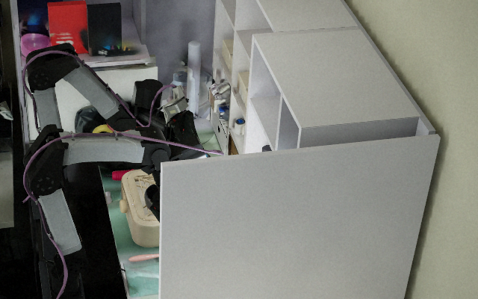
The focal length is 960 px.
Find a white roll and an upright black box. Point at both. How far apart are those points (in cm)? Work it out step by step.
White roll: at (190, 88), depth ≈ 285.9 cm
Upright black box: at (107, 34), depth ≈ 267.3 cm
Offset across the image ≈ 26.5 cm
Depth offset = 285.9 − 267.3 = 18.6 cm
Distance = √(offset across the image² + depth offset²) = √(26.5² + 18.6²) = 32.4 cm
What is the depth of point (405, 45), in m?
2.01
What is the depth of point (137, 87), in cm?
245.1
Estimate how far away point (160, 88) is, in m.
2.46
